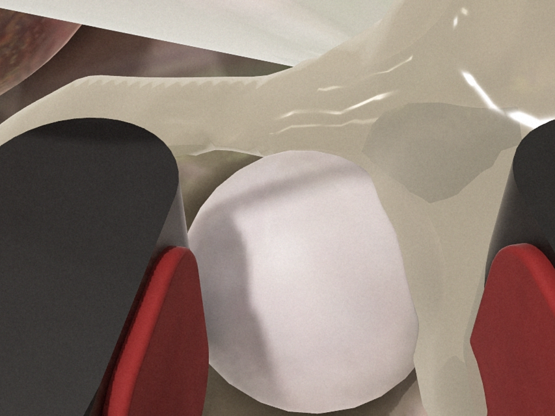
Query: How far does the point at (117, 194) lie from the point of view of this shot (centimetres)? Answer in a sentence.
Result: The point at (117, 194) appears at a camera distance of 9.0 cm.
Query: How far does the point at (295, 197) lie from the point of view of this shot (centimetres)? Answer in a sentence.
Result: The point at (295, 197) appears at a camera distance of 11.5 cm.
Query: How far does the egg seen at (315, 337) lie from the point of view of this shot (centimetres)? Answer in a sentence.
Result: The egg seen at (315, 337) appears at a camera distance of 11.1 cm.
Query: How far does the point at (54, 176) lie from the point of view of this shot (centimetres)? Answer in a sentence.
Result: The point at (54, 176) appears at a camera distance of 9.3 cm.
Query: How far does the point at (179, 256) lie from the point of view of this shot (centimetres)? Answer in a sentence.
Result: The point at (179, 256) appears at a camera distance of 8.7 cm.
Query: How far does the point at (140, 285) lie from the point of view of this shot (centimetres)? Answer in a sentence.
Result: The point at (140, 285) appears at a camera distance of 8.1 cm.
